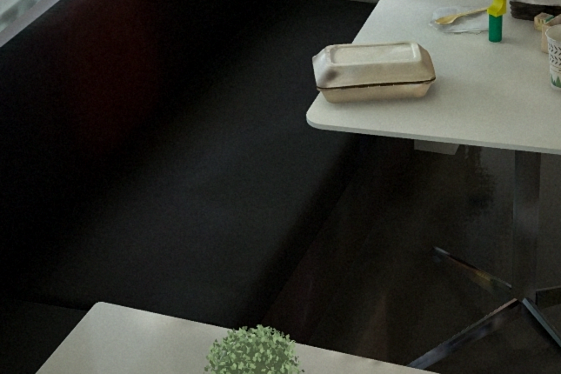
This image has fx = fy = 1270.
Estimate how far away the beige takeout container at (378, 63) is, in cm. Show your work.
Real size ≈ 23.1 cm
Edge pixels: (315, 75), (433, 67)
Size in the image = √((433 - 315)² + (75 - 67)²) = 118 px
Depth = focal length × real size / size in the image = 1270 × 23.1 / 118 = 248.6 cm
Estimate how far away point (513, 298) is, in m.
2.923
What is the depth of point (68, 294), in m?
2.405
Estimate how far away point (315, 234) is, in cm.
271.5
